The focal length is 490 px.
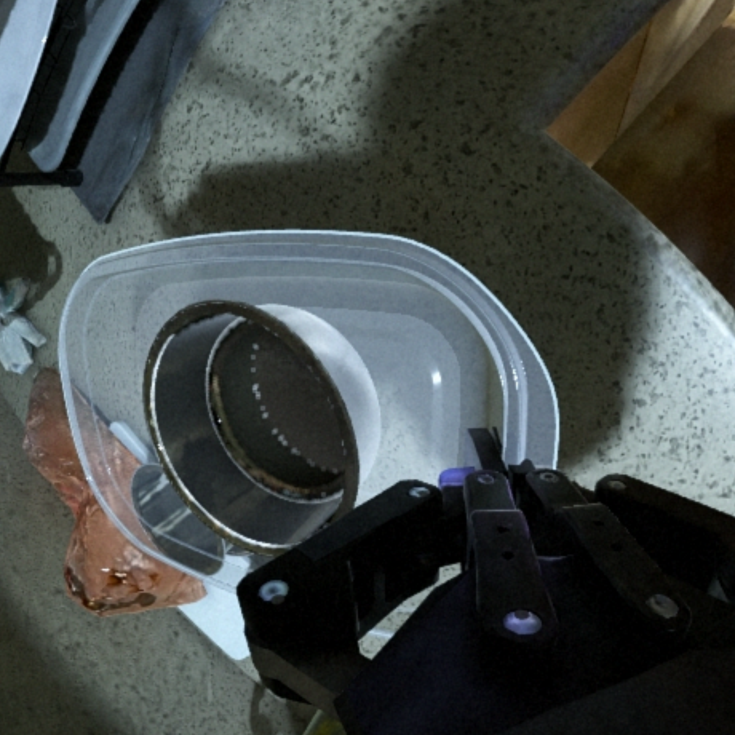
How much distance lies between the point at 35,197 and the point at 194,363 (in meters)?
0.434

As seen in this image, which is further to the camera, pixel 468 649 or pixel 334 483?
pixel 334 483

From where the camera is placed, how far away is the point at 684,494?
0.265 meters

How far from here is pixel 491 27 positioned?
0.247 m

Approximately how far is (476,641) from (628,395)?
24.7 cm

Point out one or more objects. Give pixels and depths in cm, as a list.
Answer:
- white plate (10,58): 31.5 cm

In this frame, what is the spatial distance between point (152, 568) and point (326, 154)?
1.223 ft

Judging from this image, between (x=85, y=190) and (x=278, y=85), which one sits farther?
(x=85, y=190)

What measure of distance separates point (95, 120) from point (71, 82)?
5.2cm

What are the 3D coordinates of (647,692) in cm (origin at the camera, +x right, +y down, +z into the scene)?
(2.5, 3.0, 3.2)

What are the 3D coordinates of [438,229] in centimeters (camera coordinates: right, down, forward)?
(4.3, -8.6, 29.4)

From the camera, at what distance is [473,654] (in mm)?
67

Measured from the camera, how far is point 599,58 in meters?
0.231

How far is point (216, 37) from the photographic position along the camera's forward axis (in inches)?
12.69

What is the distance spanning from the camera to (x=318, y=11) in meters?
0.287

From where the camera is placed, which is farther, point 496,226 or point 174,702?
point 174,702

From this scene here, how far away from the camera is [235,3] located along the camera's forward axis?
309 mm

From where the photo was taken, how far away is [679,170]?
0.883m
